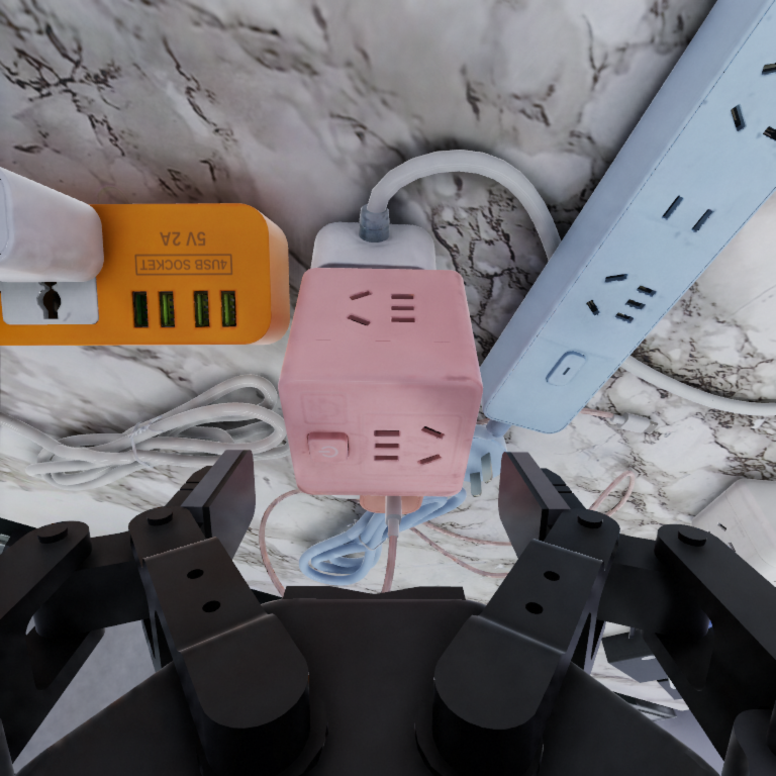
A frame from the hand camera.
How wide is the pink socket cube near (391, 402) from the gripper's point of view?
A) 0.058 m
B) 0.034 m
A) 0.058 m
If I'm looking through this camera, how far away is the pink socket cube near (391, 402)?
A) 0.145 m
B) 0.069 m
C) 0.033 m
A) 0.145 m
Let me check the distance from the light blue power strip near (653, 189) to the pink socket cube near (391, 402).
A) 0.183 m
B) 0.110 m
B) 0.110 m
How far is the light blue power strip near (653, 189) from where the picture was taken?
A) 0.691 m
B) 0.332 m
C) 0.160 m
C) 0.160 m
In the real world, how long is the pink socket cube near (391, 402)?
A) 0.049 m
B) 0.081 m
B) 0.081 m
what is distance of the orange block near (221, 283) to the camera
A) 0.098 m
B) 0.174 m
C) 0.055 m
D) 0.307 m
B) 0.174 m
